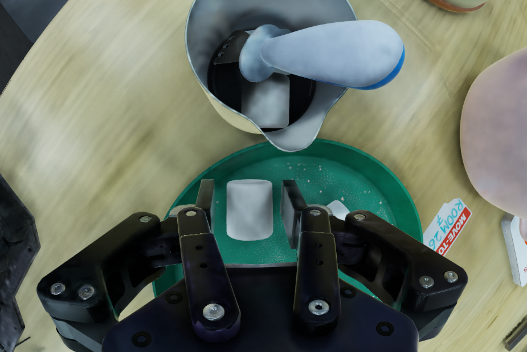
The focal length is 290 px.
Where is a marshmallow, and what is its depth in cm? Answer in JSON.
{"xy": [243, 215], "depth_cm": 15.5}
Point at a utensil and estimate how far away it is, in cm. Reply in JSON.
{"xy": [364, 55], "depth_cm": 7.5}
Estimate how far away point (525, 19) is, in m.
0.178
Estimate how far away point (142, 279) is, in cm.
10.3
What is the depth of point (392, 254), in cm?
8.8
